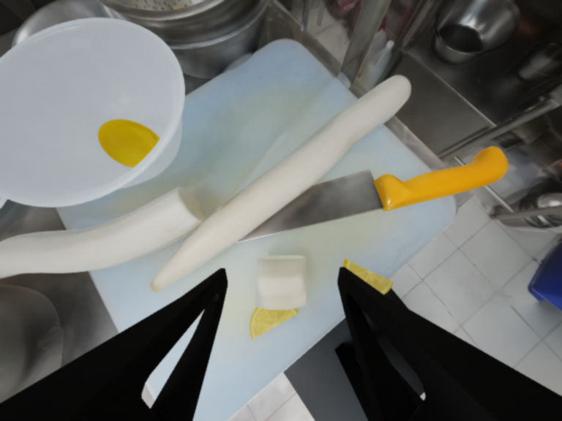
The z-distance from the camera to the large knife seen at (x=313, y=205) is 8 inches.
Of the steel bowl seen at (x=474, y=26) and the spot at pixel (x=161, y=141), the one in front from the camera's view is the spot at pixel (x=161, y=141).
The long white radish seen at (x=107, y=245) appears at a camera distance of 6 inches.
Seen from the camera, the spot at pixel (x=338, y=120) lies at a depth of 7 inches.
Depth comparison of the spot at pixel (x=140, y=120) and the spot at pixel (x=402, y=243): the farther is the spot at pixel (x=140, y=120).
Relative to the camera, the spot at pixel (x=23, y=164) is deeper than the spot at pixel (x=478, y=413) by 5 inches.
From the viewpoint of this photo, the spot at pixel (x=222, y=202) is 8 inches away.
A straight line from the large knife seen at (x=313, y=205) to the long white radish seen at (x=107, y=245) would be 8 inches long.
